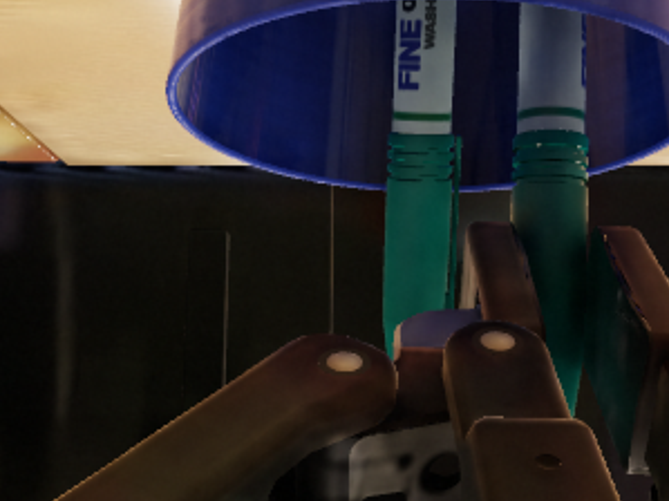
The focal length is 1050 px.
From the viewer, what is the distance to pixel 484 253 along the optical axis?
15.0 centimetres

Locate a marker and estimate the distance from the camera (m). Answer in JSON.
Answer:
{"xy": [435, 16], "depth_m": 0.183}

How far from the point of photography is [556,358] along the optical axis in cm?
15.9

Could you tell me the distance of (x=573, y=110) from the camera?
0.164 meters

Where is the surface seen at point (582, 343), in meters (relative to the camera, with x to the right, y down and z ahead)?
(0.039, 0.014, 0.163)

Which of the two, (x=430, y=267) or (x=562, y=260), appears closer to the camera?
(x=562, y=260)

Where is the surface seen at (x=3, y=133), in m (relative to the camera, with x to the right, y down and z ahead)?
(-0.147, -0.052, 0.470)

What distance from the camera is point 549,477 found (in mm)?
91

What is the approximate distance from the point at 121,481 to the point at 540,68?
10.0cm

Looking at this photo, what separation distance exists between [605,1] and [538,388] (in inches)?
1.88

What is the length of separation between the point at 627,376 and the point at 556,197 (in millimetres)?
35

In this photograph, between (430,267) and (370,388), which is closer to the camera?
(370,388)

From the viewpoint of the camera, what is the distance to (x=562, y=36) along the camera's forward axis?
164 millimetres

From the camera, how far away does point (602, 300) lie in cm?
15.3

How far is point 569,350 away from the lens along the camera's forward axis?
16.0cm

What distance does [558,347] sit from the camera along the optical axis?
0.523 feet
